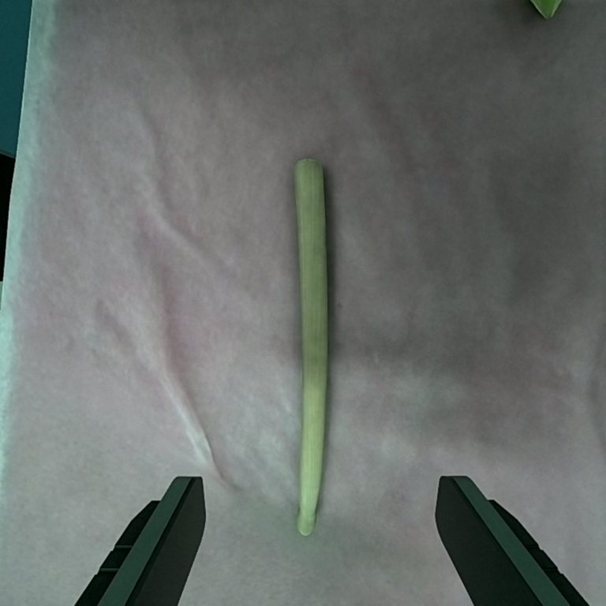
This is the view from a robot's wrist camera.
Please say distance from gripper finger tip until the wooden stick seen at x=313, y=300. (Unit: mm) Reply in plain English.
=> Close to 82 mm.
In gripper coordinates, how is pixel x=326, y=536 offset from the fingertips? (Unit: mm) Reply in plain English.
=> 12 mm right, 136 mm down and 78 mm forward in the hand's frame.
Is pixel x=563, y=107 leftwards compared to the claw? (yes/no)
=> no
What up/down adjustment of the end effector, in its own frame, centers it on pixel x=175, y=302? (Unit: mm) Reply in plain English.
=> The gripper's vertical error to pixel x=175, y=302, expressed in its own frame, is 49 mm up.
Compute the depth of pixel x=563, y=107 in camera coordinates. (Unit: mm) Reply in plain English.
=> 123 mm.
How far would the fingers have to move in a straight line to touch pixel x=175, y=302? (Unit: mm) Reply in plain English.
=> Pixel x=175, y=302 is 123 mm away.
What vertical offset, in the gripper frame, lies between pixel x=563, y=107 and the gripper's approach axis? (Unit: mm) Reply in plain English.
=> Roughly 156 mm up.
